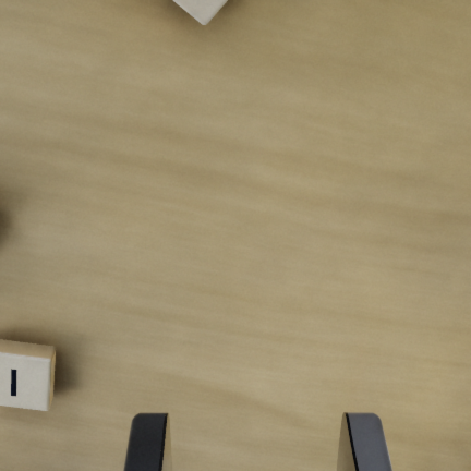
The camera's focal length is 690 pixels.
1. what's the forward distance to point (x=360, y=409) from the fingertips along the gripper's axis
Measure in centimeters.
4.6 cm
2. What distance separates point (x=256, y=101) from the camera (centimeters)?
14.9 cm
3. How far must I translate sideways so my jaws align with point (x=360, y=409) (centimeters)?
right 3.2 cm
